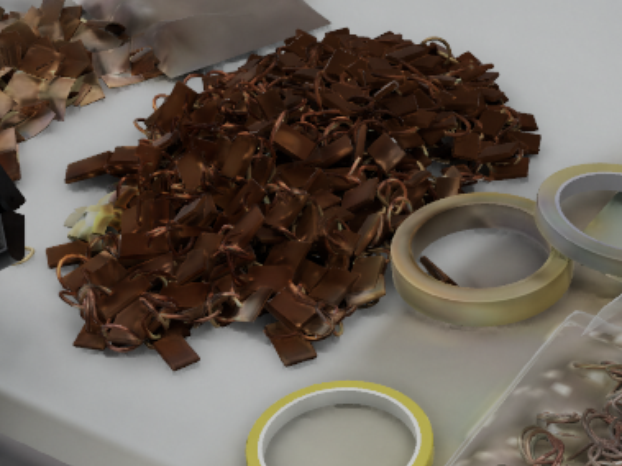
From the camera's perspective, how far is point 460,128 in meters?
1.056

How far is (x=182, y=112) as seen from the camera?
41.65 inches

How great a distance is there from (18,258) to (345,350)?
0.174m

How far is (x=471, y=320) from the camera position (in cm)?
91.8

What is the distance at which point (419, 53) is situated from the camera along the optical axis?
107.0cm

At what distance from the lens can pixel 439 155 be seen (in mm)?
1041

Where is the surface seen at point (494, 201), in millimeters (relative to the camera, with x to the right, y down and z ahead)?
(103, -18, 981)

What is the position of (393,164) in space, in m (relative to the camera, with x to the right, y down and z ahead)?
(0.047, -0.039, 0.996)

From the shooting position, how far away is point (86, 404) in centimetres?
90.1

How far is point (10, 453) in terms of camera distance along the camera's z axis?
2.884 ft

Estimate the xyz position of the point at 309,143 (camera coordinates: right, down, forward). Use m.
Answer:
(-0.001, -0.051, 1.005)

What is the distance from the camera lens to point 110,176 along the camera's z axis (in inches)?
41.99

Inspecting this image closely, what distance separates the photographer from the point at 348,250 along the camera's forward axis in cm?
95.3
